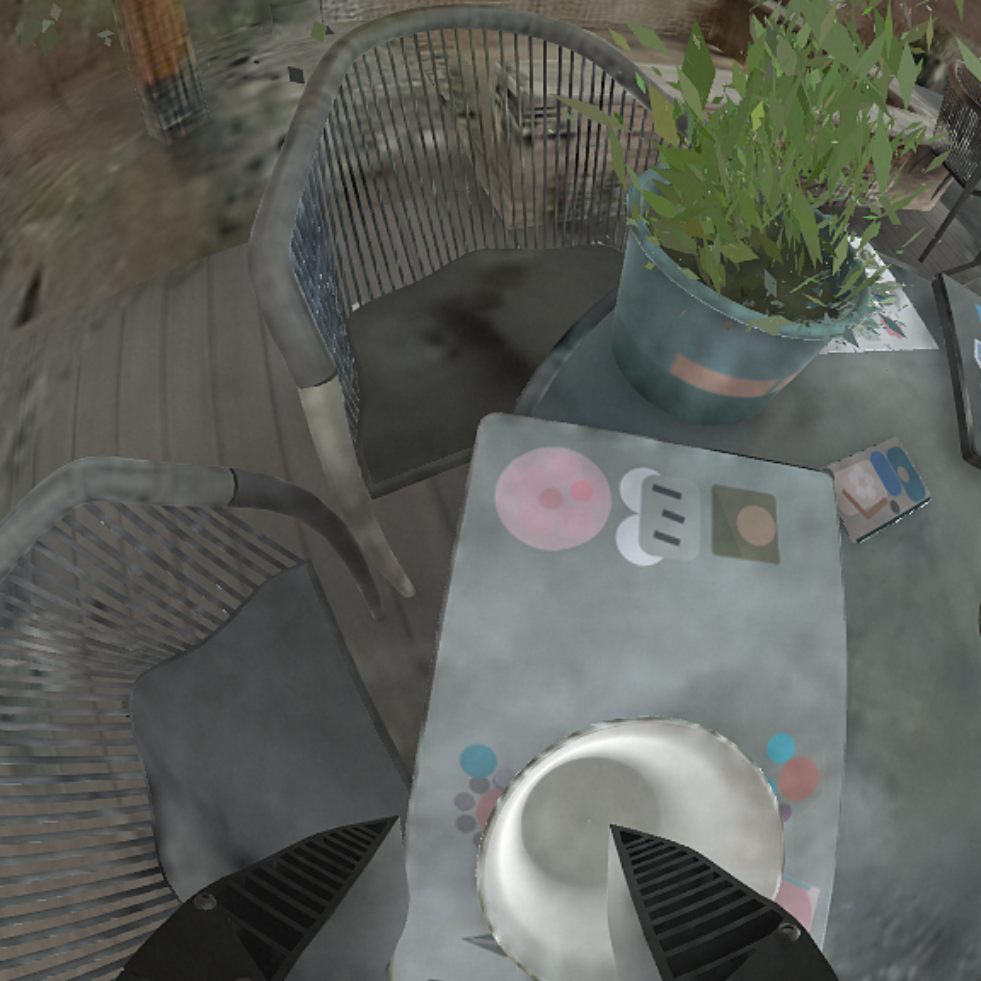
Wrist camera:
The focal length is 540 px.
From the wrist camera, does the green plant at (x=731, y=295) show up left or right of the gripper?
right

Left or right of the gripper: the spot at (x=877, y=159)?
right

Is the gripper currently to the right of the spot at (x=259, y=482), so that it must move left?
Yes.

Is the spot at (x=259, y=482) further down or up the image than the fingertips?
Up.

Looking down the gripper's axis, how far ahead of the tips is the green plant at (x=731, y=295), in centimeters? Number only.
14.6

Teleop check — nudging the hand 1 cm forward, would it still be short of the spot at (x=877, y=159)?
Yes.

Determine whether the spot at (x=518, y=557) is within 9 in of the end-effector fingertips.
Yes.

